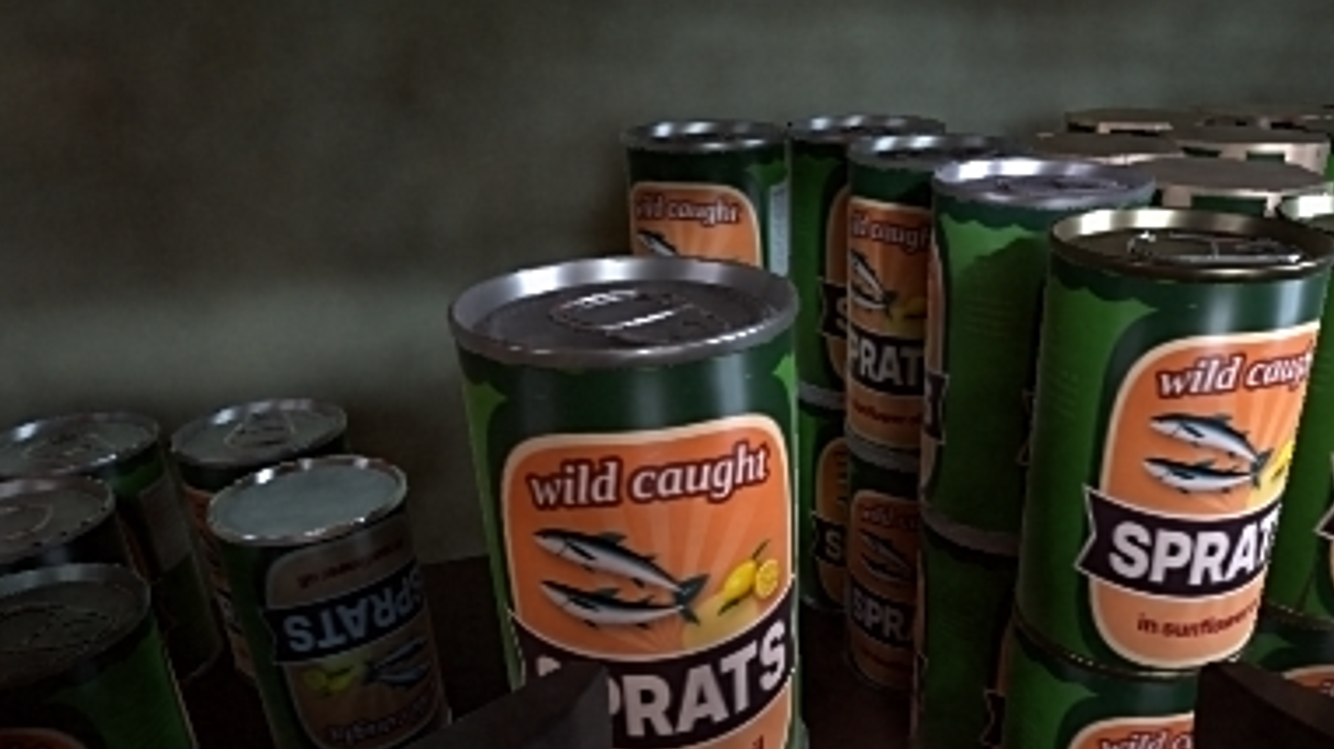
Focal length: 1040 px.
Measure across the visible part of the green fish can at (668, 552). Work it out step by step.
True size ≈ 4.9 cm
Edge pixels: (490, 554), (797, 551)
Size in pixels = √((797 − 490)² + (554 − 551)²) = 307 px
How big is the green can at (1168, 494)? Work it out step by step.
True size ≈ 10.1 cm
Edge pixels: (1150, 682), (1197, 206)
Size in pixels = √((1197 − 1150)² + (682 − 206)²) = 478 px
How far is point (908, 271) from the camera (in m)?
0.293
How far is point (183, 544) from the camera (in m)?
0.362
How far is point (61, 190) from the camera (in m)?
0.347
